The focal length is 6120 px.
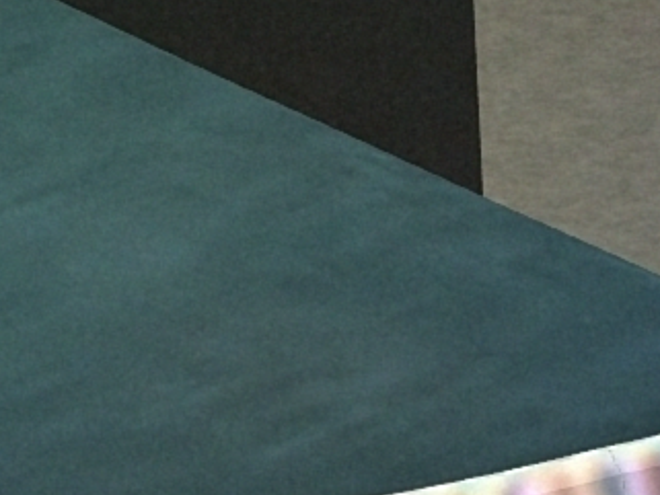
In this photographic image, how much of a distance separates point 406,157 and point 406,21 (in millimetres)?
25

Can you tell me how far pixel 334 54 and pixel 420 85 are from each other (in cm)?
2.1

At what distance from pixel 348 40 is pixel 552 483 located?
18.98 inches

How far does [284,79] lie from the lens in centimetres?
104.9

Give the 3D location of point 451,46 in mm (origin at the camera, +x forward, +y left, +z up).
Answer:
(1069, -21, 35)

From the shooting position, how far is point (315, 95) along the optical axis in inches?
41.52

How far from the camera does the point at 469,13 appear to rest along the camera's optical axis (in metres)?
1.069

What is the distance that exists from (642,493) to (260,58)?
471mm

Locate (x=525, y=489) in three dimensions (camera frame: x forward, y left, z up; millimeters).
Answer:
(576, -18, -23)

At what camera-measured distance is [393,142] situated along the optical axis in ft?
3.506

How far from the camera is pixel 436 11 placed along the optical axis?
1.064 m

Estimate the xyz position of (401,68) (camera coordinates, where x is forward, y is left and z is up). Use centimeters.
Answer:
(106.4, -1.3, 3.1)

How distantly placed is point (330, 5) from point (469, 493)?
0.479 m

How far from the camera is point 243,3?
1039 millimetres

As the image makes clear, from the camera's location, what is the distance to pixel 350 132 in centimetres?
106.2

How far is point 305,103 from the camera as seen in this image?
105.4 centimetres

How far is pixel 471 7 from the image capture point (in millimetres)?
1069
